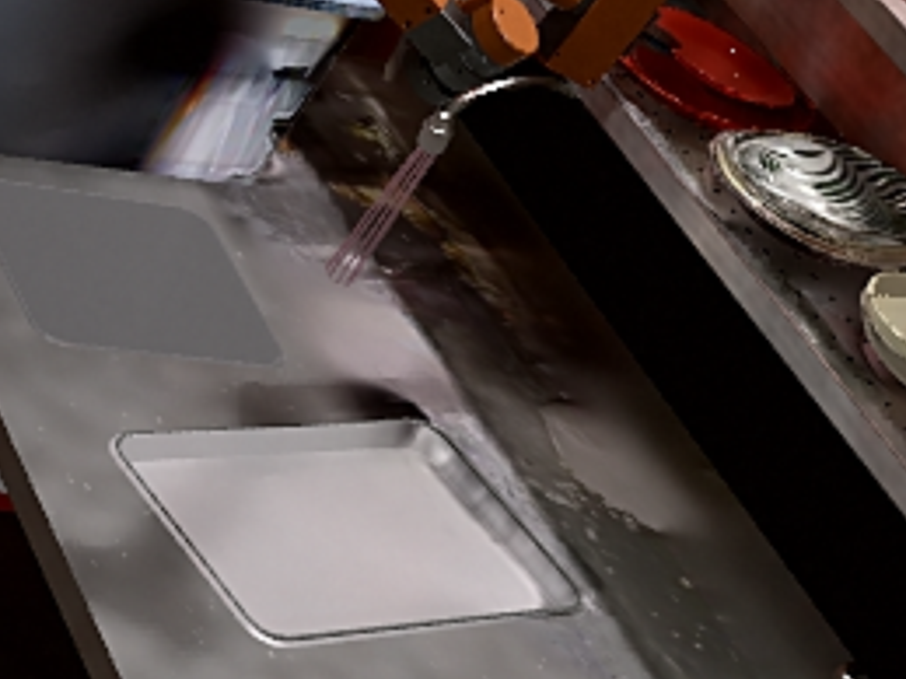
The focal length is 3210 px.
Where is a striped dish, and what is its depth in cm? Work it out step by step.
Pixel: (795, 173)
Edge pixels: (727, 137), (891, 219)
Apparent size = sqrt((891 - 727)**2 + (219 - 137)**2) = 183 px
Real size ~ 19.5 cm
Depth = focal length * real size / apparent size = 3210 * 19.5 / 183 = 342.0 cm
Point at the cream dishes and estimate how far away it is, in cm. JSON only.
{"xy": [886, 348], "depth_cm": 318.7}
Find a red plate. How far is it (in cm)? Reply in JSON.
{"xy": [729, 64], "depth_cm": 361.1}
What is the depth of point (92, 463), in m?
3.228
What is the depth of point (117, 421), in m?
3.312
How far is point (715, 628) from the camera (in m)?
3.531
